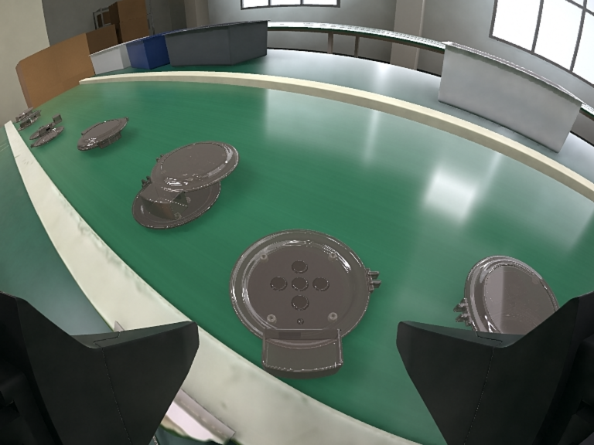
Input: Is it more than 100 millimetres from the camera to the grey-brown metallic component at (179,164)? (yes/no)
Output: yes
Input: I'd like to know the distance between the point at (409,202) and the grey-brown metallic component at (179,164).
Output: Approximately 222 millimetres.
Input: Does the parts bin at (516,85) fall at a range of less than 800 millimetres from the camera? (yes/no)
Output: yes
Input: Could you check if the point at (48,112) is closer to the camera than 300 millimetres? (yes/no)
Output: no
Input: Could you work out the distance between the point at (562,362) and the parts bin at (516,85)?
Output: ~522 millimetres
